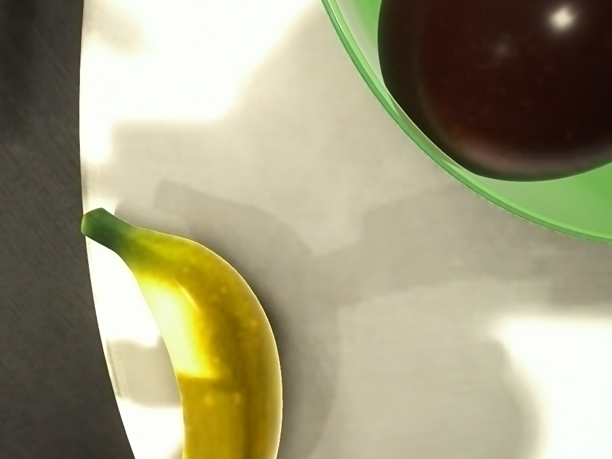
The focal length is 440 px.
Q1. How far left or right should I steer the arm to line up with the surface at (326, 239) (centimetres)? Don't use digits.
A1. three centimetres to the right

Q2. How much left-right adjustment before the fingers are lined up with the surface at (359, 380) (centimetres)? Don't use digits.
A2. four centimetres to the right

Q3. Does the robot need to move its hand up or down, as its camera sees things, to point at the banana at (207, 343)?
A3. up

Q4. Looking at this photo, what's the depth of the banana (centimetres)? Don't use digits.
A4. fourteen centimetres

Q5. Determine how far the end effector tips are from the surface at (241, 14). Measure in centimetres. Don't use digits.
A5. fourteen centimetres

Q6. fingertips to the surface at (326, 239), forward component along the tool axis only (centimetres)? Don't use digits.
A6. six centimetres

